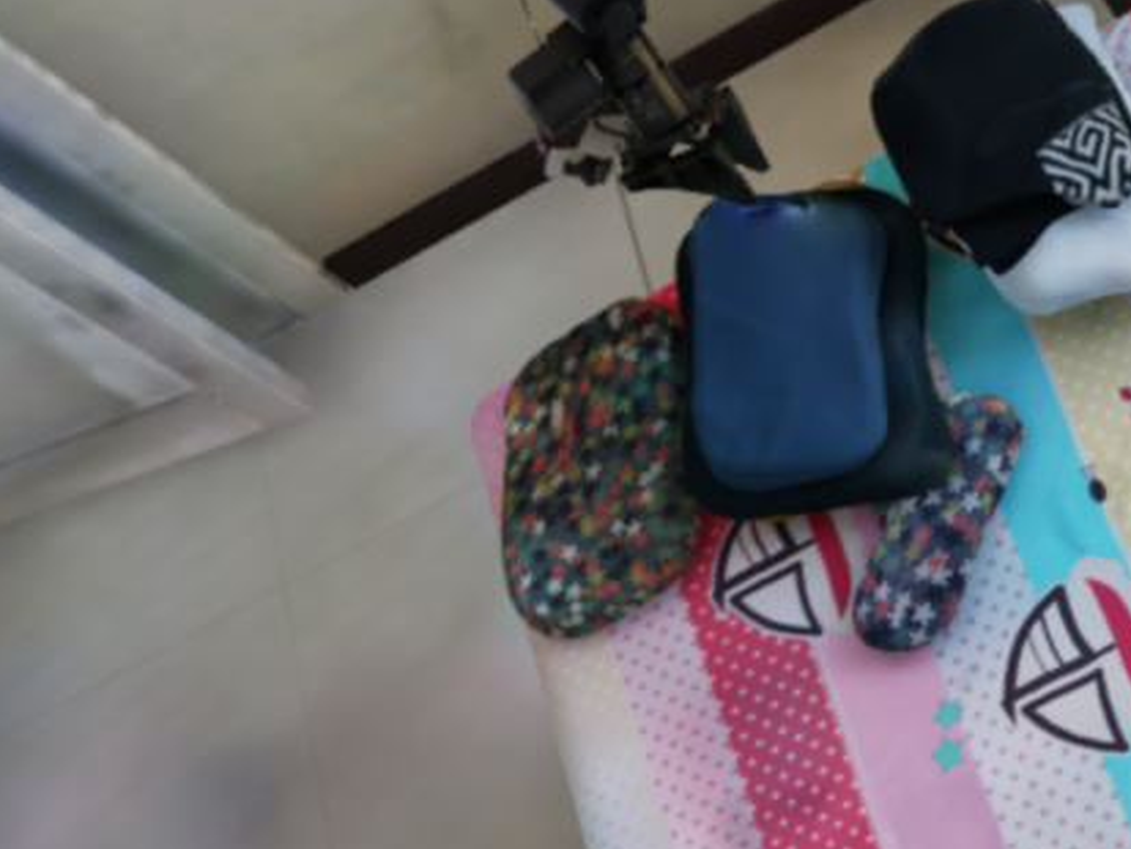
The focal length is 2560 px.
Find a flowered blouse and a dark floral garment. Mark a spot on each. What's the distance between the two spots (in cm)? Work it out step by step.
Flowered blouse: at (565, 472), depth ≈ 247.2 cm
Dark floral garment: at (907, 590), depth ≈ 227.0 cm
Gap in the image plane ≈ 34.9 cm
Depth gap = 247.2 − 227.0 = 20.2 cm
Straight-line distance = √(gap in the image plane² + depth gap²) = √(34.9² + 20.2²) = 40.3 cm
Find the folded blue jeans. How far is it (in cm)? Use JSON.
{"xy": [748, 398], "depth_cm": 233.3}
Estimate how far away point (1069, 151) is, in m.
2.215
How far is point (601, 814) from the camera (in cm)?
235.8
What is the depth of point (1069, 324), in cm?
235.0
